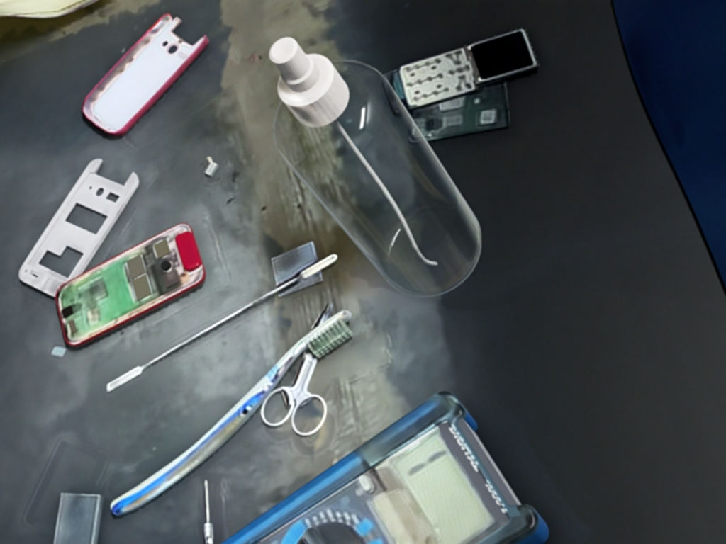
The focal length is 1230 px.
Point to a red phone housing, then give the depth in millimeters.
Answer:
(142,270), 841 millimeters

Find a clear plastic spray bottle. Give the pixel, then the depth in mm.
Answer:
(415, 241), 699 mm

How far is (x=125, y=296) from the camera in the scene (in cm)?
83.8

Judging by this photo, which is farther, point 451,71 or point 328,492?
point 451,71

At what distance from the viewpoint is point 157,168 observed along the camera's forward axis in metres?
0.893

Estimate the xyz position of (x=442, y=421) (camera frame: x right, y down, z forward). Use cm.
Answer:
(4.5, 8.5, 69.2)

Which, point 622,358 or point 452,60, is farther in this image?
point 452,60

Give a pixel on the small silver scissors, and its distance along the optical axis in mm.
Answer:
(300, 383), 767 mm

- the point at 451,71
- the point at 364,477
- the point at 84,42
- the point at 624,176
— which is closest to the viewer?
the point at 364,477

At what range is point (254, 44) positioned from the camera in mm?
913

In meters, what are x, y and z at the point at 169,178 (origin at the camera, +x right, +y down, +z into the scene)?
(-0.139, -0.068, 0.884)

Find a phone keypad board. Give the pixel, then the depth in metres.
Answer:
(462, 66), 0.828 metres

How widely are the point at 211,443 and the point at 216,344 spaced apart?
0.074 meters

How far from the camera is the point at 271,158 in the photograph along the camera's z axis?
85.9 cm

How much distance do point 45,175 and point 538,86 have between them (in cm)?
38.0

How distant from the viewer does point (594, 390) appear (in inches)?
27.59

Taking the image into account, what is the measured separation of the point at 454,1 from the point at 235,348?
28.9 centimetres

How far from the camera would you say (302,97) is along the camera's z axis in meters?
0.607

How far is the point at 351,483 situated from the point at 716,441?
0.202 metres

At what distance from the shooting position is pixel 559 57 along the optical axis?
0.811 meters

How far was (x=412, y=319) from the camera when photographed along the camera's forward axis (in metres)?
0.763

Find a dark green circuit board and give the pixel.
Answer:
[495,114]
